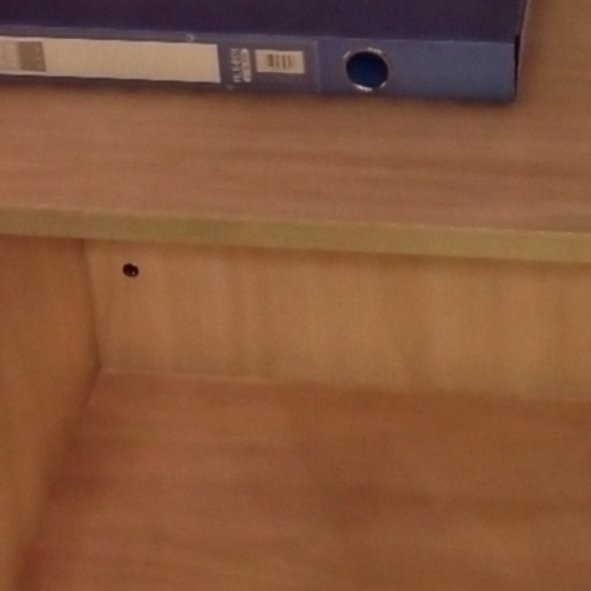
Q1. Estimate how far from the lens point x=267, y=533 is.
A1. about 154 cm

Q2. Please report the distance between the lens and point x=280, y=100.
A2. about 123 cm

Q3. How far is point x=334, y=590 located from point x=140, y=489?
A3. about 18 cm

Q4. Of point x=551, y=82 and point x=334, y=590, which lies nearer to the camera?
A4. point x=551, y=82

Q5. Quick sanity check: point x=140, y=489 more than 70 cm out from the camera?
A5. yep

Q6. What distance separates point x=184, y=251 from the camera?
A6. about 162 cm

Q7. What distance is point x=57, y=328 from the camera at?
A7. about 158 cm

Q8. how far is point x=184, y=251 from point x=57, y=328 in real life
A8. about 11 cm

